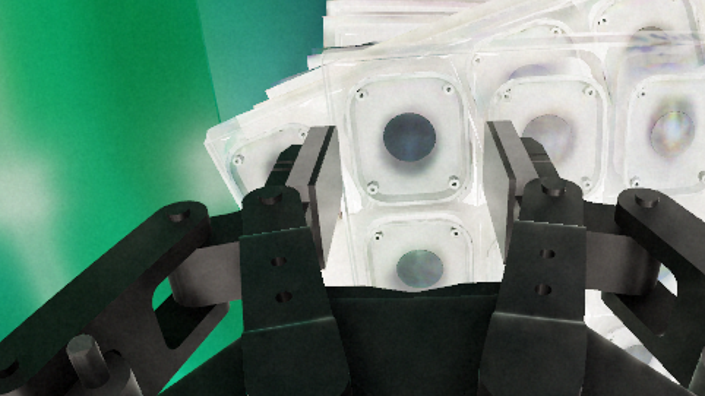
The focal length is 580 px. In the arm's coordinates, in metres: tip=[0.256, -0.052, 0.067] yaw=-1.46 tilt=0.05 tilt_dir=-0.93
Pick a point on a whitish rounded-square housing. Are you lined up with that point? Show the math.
Whitish rounded-square housing: pixel (404, 143)
Going straight down, the gripper lands at: (408, 135)
Offset right in the picture ~ -0.001 m
Offset up in the picture ~ -0.003 m
Picture right, in the arm's axes = (cos(yaw), sin(yaw)) = (cos(-1.46), sin(-1.46)) = (0.111, -0.994)
Picture up, in the arm's axes = (-sin(yaw), cos(yaw)) = (0.994, 0.111)
Move = offset right * picture right + offset up * picture up = -0.001 * (0.111, -0.994) + (-0.003) * (0.994, 0.111) = (-0.003, 0.001) m
Goal = tip + move = (0.256, -0.052) + (-0.003, 0.001) = (0.253, -0.051) m
Distance to move = sqrt((-0.003)**2 + 0.001**2) = 0.003 m
Lined up (within 0.02 m)? 0.003 < 0.02, so yes
